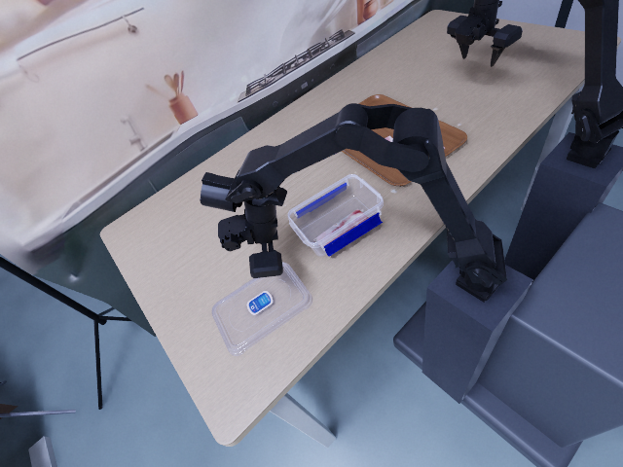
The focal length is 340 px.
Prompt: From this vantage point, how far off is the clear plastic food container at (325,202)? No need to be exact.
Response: Roughly 34 in from the viewpoint.

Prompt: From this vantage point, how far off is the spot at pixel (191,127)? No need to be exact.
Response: Roughly 46 in from the viewpoint.

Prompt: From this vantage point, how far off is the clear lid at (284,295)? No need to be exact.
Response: Roughly 30 in from the viewpoint.

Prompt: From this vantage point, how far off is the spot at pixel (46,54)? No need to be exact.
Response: Roughly 32 in from the viewpoint.

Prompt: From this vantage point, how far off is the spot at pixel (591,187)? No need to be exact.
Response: Roughly 30 in from the viewpoint.

